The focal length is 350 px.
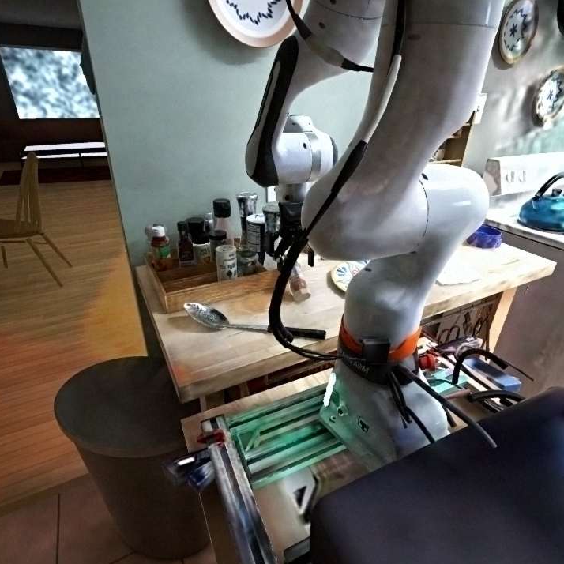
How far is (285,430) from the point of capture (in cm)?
61.4

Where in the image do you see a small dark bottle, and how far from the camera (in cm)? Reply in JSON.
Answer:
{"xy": [186, 256], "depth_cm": 93.2}

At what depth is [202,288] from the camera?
831 millimetres

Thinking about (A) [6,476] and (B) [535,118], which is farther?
(B) [535,118]

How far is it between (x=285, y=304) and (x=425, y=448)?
49.6cm

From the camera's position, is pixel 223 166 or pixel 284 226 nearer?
pixel 284 226

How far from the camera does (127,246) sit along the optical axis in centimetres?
100.0

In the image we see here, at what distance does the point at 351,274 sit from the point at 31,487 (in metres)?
1.482

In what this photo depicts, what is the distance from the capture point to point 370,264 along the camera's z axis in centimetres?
51.8

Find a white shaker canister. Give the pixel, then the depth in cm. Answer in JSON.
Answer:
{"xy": [223, 270], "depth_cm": 86.2}

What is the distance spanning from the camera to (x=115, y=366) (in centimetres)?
108.3

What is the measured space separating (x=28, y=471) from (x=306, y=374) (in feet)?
4.100

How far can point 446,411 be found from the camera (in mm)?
536

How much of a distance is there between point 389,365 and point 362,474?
193 millimetres

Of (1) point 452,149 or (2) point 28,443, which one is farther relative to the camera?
(2) point 28,443

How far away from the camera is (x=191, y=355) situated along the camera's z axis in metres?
0.692

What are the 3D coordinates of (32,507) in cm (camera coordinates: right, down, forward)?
(-92.5, 83.6, 132.0)

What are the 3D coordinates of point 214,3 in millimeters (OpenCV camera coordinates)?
(-157, -648, 807)

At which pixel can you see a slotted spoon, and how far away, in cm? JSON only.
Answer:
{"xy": [188, 307], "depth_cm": 77.3}

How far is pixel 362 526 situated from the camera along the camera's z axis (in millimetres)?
335
